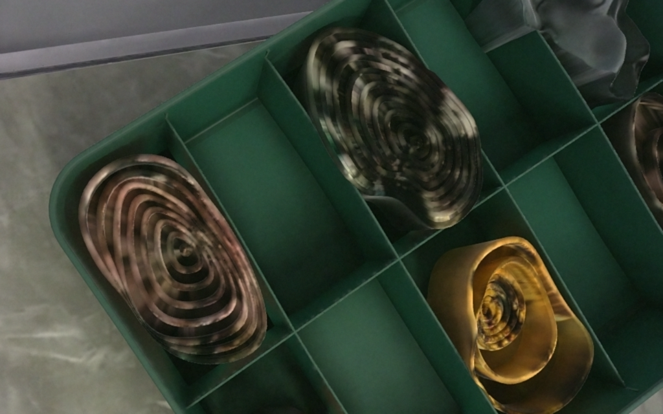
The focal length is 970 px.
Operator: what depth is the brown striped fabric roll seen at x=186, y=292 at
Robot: It's 17.5 inches away.
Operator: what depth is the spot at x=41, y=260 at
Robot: It's 19.0 inches away.
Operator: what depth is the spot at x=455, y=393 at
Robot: It's 19.7 inches away.
